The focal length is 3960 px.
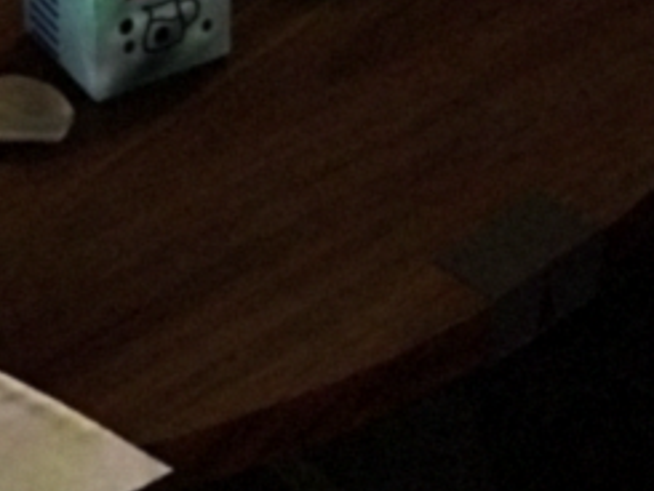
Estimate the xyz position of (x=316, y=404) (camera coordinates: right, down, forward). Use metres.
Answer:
(-0.003, 0.048, 1.197)

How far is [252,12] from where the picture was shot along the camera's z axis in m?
1.332

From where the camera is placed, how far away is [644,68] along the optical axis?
1.314m

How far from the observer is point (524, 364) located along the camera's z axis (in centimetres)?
265.9

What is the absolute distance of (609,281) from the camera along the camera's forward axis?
268.9cm

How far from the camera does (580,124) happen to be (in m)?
1.291

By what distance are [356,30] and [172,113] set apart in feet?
0.248

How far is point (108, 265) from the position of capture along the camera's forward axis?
1.233 meters

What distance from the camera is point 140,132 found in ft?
4.208

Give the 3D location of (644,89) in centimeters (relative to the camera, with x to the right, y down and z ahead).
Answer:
(10.5, -5.1, 130.5)

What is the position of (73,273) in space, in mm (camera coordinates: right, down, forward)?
(-79, 9, 1230)

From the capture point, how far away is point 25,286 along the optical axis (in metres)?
1.224

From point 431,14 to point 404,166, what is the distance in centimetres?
8.1

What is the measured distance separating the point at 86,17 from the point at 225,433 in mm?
163

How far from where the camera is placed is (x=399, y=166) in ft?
4.175
